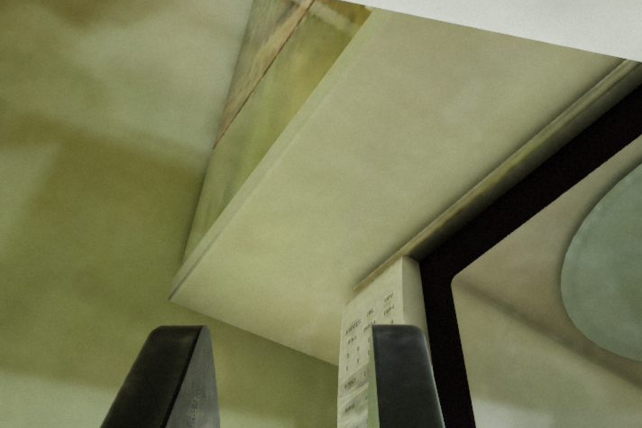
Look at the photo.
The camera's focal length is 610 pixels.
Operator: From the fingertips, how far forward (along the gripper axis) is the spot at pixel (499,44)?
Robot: 39.5 cm.
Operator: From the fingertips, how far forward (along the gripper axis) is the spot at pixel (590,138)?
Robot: 38.3 cm.
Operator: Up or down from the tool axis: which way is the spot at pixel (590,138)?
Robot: Down.
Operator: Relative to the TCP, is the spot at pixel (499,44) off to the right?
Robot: Yes.
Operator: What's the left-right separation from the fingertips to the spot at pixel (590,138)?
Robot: Right: 19.6 cm.
